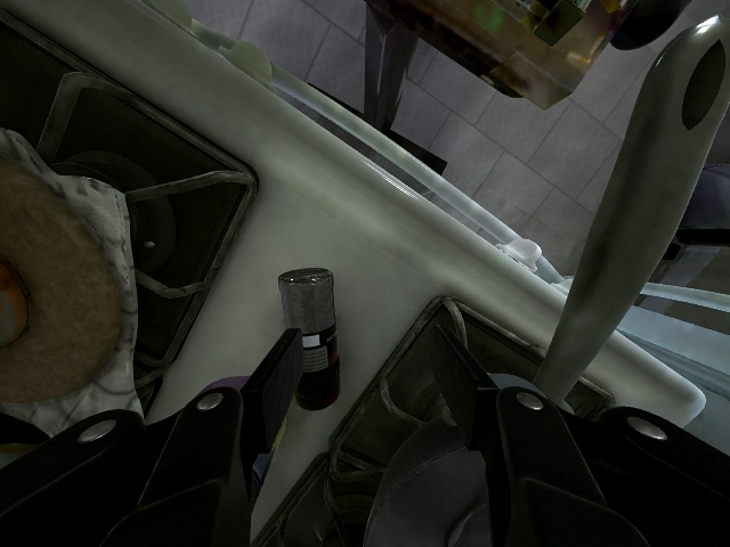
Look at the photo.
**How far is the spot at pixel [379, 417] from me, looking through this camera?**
Depth: 24.3 cm.

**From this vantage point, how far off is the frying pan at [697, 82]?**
Maybe 5.8 cm.

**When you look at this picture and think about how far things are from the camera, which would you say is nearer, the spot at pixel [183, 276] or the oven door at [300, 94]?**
Going with the spot at pixel [183, 276].

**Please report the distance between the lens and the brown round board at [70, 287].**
Depth: 13.8 cm.

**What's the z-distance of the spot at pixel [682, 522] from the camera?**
Somewhere near 4.2 cm.

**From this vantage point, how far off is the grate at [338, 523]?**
21.1 cm from the camera.

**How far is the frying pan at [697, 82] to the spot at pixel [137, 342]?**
It's about 36.8 cm.

